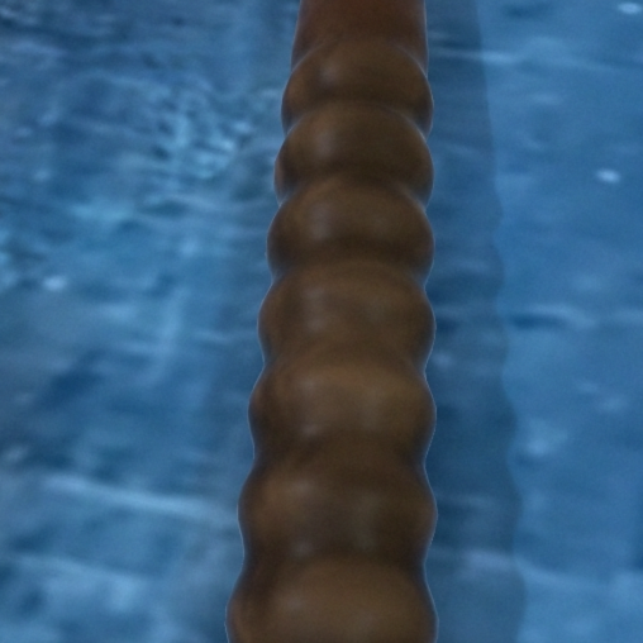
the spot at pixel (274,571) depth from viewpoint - 9.1cm
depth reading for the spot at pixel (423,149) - 13.7cm
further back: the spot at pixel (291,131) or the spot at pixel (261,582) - the spot at pixel (291,131)
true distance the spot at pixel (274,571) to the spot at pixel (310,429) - 2.3cm
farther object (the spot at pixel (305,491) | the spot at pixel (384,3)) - the spot at pixel (384,3)
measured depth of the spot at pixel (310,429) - 10.1cm
